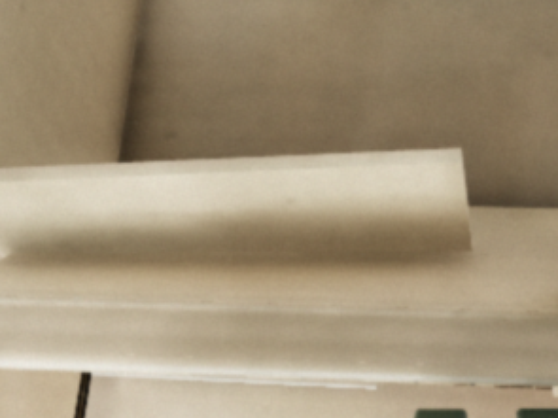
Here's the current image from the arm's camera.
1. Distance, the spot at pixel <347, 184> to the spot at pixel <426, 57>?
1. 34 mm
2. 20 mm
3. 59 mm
3. 59 mm
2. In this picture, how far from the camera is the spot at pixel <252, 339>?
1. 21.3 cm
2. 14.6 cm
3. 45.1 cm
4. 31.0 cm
2. 14.6 cm
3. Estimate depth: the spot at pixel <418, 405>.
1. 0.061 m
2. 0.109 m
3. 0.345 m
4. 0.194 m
4. 0.194 m
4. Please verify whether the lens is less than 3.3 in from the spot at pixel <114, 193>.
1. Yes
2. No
2. No
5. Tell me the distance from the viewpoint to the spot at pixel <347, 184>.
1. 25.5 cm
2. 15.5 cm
2. 15.5 cm
